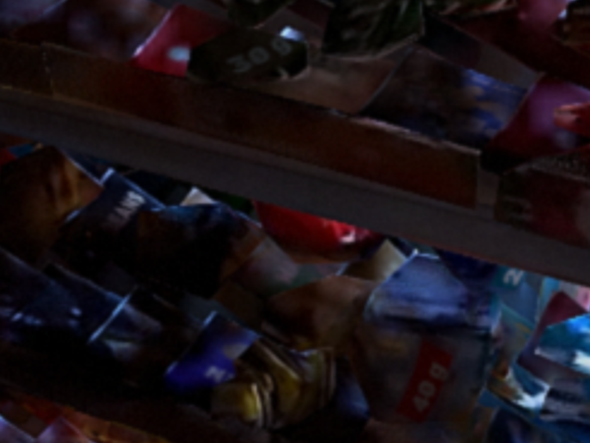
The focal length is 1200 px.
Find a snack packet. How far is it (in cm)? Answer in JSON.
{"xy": [392, 357], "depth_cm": 105.8}
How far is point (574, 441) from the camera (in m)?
1.099
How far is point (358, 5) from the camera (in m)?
0.873
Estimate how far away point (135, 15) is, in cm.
95.9
